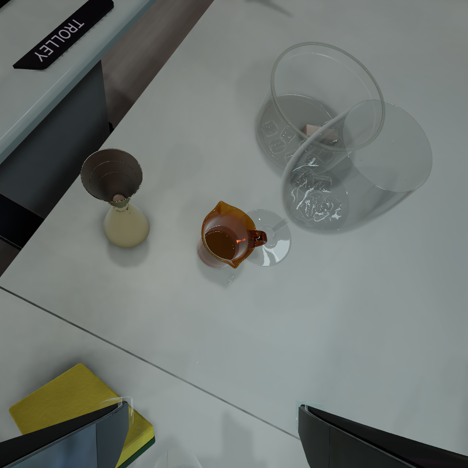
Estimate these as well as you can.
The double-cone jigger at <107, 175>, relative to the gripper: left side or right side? Left.
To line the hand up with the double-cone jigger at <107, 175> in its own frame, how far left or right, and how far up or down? Left: 92 millimetres; up: 133 millimetres.
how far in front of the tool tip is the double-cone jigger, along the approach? 113 millimetres.
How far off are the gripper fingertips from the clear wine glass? 145 millimetres.
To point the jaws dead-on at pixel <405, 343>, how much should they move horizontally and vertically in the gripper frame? Right: 249 millimetres; down: 53 millimetres.
